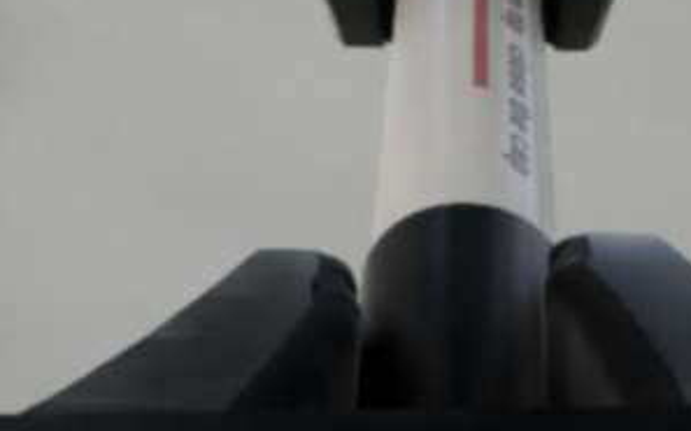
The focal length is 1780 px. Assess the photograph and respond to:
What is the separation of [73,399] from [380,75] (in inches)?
10.75

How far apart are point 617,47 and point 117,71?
0.101 m

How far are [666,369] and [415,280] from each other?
0.033 meters

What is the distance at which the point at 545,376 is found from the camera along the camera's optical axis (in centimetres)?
10.7

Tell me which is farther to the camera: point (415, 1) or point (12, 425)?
point (415, 1)

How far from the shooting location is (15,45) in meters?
0.370

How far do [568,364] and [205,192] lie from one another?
0.228 meters

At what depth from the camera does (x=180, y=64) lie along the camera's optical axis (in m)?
0.361

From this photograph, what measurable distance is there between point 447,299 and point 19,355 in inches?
7.34

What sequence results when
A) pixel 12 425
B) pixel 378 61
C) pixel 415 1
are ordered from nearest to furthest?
1. pixel 12 425
2. pixel 415 1
3. pixel 378 61

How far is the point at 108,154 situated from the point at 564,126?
0.086 metres

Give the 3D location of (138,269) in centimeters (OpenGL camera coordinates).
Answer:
(-3.5, -0.9, -30.6)

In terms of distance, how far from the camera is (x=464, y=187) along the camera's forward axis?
124 millimetres

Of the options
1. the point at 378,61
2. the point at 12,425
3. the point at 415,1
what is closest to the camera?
the point at 12,425

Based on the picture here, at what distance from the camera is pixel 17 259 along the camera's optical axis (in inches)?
12.21

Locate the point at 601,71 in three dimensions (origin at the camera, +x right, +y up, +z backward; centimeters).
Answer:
(5.1, 2.9, -35.3)

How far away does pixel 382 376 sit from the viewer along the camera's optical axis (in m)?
0.110

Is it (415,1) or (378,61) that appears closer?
(415,1)

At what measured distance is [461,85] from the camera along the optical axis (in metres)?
0.135

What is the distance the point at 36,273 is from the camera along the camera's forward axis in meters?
0.307

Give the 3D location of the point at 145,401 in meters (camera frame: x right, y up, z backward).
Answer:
(-0.009, -0.009, -0.084)

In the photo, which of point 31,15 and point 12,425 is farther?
point 31,15

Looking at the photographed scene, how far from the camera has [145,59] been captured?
0.363 m
